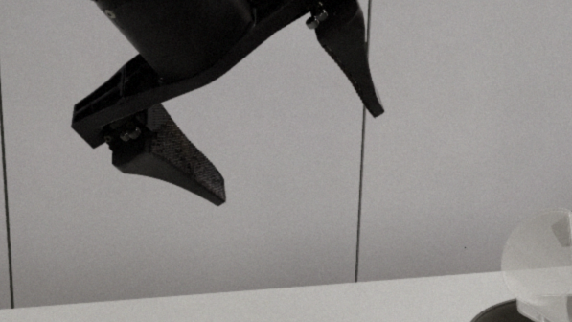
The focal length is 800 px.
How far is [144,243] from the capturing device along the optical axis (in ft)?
2.955

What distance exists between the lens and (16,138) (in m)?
0.837

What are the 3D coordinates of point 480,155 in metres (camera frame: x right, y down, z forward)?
(0.240, -0.006, 0.981)

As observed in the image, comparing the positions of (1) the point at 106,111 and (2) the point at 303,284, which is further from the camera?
(2) the point at 303,284

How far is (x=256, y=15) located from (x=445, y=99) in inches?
23.69

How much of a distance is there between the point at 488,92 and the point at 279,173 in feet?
0.898

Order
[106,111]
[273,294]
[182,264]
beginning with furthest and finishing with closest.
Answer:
[182,264] > [273,294] > [106,111]

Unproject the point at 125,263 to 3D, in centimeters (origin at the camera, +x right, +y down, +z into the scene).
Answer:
(-18.1, 11.5, 90.1)

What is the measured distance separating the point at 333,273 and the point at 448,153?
20.2 centimetres

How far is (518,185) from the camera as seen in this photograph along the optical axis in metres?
1.005

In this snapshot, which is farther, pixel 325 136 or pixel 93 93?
pixel 325 136

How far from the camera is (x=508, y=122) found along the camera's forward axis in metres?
0.979

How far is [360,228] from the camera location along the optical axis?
3.164 ft

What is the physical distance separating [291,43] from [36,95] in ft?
0.913

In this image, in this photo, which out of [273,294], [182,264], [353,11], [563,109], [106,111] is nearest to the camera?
[353,11]

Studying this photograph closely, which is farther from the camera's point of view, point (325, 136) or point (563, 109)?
point (563, 109)

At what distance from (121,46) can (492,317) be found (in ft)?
1.540

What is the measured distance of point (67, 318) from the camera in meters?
0.791

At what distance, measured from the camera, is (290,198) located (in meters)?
0.932

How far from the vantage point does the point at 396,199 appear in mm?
967

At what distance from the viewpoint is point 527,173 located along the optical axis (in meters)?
1.004

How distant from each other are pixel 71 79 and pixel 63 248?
18.8 cm

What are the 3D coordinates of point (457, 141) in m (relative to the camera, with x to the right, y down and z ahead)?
(0.208, -0.024, 0.968)
